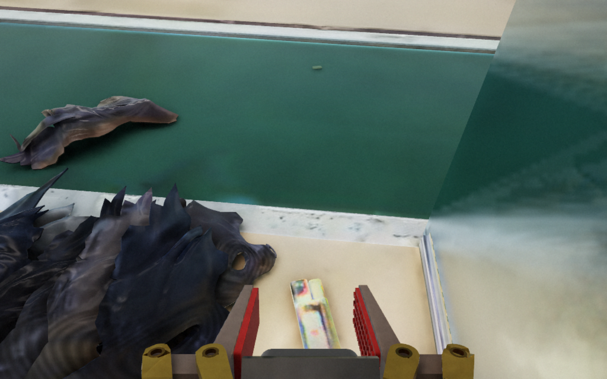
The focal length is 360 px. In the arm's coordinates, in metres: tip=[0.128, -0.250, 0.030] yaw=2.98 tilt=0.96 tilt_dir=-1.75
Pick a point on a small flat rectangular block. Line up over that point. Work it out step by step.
Small flat rectangular block: at (311, 300)
Going straight down, the gripper lands at: (301, 358)
Gap right in the picture: about 0.007 m
Gap up in the picture: about 0.039 m
Picture right, in the arm's axes = (cos(yaw), sin(yaw)) = (cos(2.98), sin(2.98)) = (-0.987, 0.161)
Picture up, in the arm's axes = (-sin(yaw), cos(yaw)) = (-0.161, -0.987)
Move = gap right * picture right + gap up * picture up = 0.007 * (-0.987, 0.161) + 0.039 * (-0.161, -0.987) = (-0.013, -0.037) m
New position = tip + move = (0.128, -0.250) + (-0.013, -0.037) = (0.115, -0.287) m
Distance to move = sqrt((-0.013)^2 + (-0.037)^2) = 0.039 m
Lined up before moving (within 0.02 m)? 0.039 >= 0.02, so no
